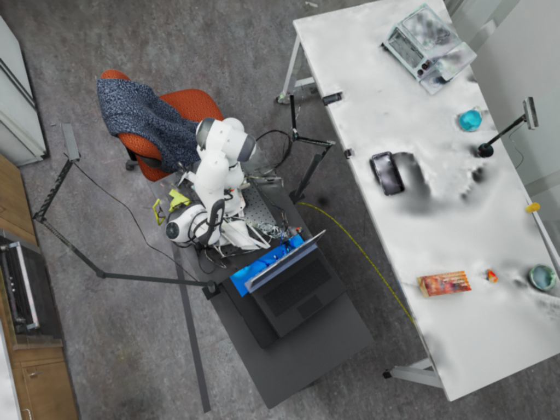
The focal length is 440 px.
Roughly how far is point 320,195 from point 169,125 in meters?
1.263

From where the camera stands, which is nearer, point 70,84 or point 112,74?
point 112,74

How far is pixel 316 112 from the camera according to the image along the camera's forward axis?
10.797 ft

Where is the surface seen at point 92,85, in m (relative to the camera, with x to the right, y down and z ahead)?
(-1.316, -0.874, 3.120)

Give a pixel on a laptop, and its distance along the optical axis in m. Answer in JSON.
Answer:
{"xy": [288, 298], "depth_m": 2.031}

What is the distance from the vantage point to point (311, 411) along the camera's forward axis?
2722mm

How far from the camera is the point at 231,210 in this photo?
2159 mm

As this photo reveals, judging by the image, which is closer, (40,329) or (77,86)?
(40,329)

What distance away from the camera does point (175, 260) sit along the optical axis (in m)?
2.864

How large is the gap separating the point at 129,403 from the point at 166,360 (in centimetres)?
30.5

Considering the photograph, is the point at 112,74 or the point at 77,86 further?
the point at 77,86

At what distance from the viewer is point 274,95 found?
328.6 cm

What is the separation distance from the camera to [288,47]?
3.415m

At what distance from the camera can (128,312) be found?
2.741 meters

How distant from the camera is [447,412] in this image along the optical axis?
9.269 ft

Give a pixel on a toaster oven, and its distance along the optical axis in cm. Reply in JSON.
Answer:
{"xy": [431, 40], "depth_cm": 238.8}

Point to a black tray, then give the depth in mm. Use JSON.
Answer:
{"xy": [393, 186], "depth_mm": 2343}

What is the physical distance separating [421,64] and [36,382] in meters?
2.508

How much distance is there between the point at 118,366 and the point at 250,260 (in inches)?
46.00

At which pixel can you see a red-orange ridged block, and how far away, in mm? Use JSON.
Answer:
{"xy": [450, 285], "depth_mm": 2158}

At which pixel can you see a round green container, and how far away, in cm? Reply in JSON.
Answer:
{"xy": [543, 274], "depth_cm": 231.6}

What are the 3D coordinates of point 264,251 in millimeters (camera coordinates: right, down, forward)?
(-75, 207, 2202)
